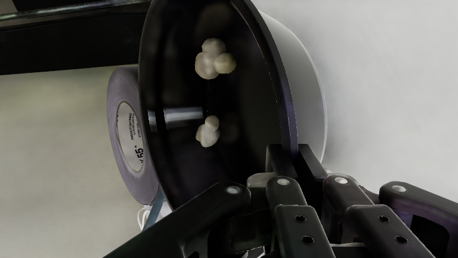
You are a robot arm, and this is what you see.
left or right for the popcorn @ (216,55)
left
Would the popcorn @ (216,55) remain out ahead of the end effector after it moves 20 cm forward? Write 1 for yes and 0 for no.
0
